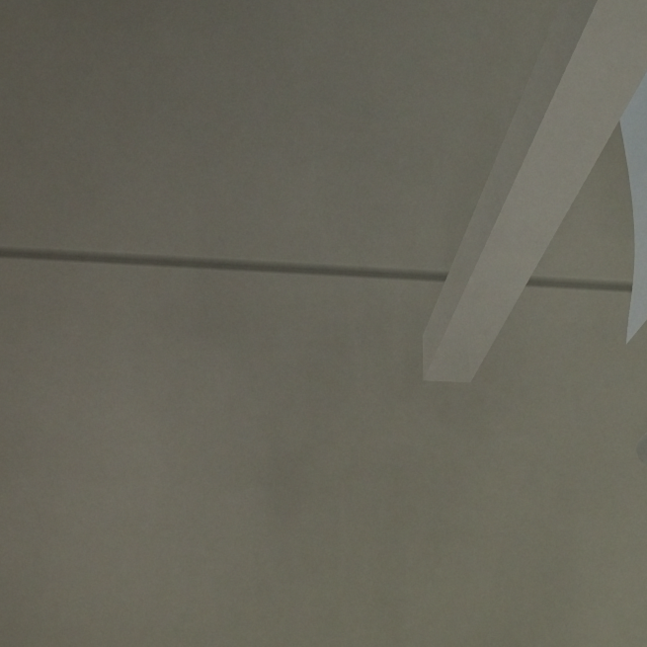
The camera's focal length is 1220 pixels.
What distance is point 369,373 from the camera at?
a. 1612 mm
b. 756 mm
b.
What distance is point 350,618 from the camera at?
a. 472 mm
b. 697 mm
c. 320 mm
b.
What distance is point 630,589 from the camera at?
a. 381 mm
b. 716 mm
b.
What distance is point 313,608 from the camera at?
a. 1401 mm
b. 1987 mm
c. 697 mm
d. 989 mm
c.
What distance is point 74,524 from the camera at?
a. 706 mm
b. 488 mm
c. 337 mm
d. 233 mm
a.
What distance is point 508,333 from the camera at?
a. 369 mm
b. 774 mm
b.
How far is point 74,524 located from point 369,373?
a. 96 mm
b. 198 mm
b.
